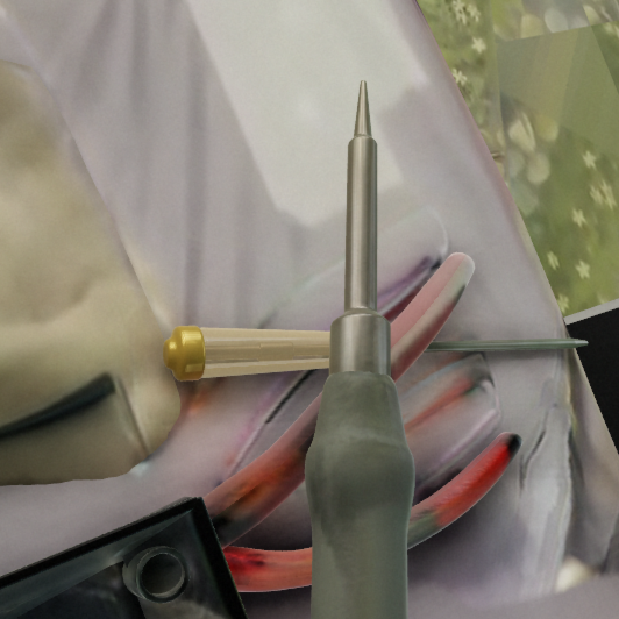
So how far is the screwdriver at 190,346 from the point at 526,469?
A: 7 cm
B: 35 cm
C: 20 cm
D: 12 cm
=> D
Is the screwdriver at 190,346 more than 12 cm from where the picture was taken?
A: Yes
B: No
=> A
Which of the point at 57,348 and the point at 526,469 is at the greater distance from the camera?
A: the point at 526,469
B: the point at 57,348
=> A
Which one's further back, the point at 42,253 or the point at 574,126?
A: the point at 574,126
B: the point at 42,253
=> A
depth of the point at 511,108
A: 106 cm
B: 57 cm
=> A
